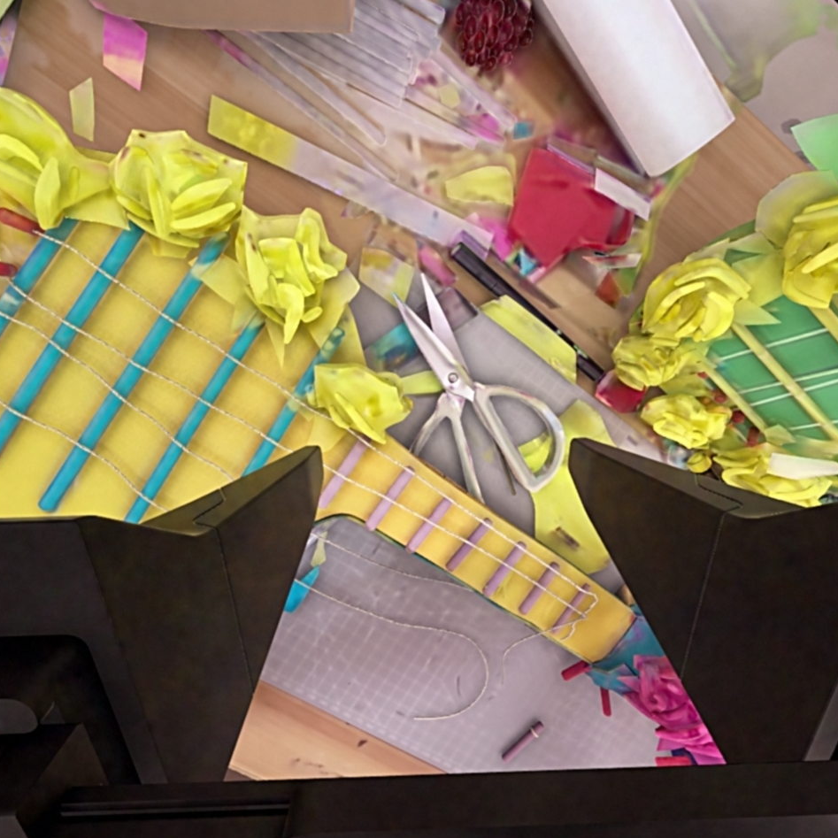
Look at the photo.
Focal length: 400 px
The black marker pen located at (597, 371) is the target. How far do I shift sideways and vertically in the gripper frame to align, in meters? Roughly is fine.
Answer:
You'd move 0.12 meters to the right and 0.02 meters down.
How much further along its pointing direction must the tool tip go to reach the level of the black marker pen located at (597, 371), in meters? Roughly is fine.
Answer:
That'd be 0.17 meters.
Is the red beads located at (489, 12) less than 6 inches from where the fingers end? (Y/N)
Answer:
N
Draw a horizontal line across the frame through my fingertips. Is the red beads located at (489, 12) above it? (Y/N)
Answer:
Y.
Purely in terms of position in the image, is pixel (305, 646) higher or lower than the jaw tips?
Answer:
In the image, pixel (305, 646) appears lower than the jaw tips.
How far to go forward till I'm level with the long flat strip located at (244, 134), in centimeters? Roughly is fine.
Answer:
Close to 18 centimeters.
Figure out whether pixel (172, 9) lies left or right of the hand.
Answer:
Left, as far as I can tell.
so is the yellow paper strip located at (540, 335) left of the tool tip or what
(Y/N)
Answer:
N
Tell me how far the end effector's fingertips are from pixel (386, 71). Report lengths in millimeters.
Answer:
255 millimeters from the fingertips.
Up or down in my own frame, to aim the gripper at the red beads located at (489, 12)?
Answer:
In the gripper frame, pointing straight at the red beads located at (489, 12) requires the gripper to move up.
